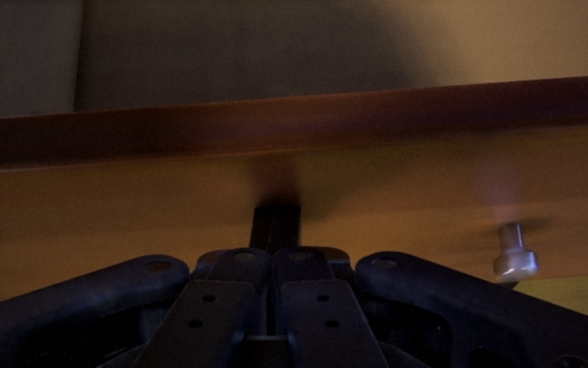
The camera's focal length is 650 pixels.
(1) I'm trying to aim at point x=489, y=75 — tell me the sideways and up/down shift.
Solution: Needs 8.9 centimetres to the right and 3.5 centimetres up to point at point x=489, y=75.
(2) how much further does the gripper need to advance to be level with point x=119, y=37
Solution: 12.7 centimetres along the approach axis.
(3) In the image from the wrist camera, what shift lines the gripper up on point x=119, y=37?
Solution: Just 7.4 centimetres to the left and 5.0 centimetres up.
(4) Moving forward 2.1 centimetres along where it's aimed, does the hand stay short of point x=583, y=240? Write 1 for yes and 0 for no.
Solution: 1
(5) Right or left: which way to slide the gripper toward point x=583, y=240?
Solution: Point x=583, y=240? right.
(6) What's the remaining forward stroke to point x=489, y=75?
Solution: 11.1 centimetres more.
